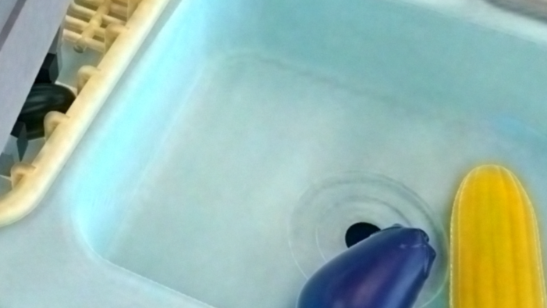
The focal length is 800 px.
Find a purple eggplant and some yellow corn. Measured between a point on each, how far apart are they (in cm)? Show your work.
Purple eggplant: pixel (335, 299), depth ≈ 27.5 cm
Yellow corn: pixel (496, 247), depth ≈ 29.3 cm
Difference across the image ≈ 6.4 cm
Depth difference = 29.3 − 27.5 = 1.8 cm
Distance = √(difference across the image² + depth difference²) = √(6.4² + 1.8²) = 6.6 cm
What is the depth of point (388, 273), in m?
0.282
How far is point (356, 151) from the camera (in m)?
0.360
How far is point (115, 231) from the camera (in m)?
0.326
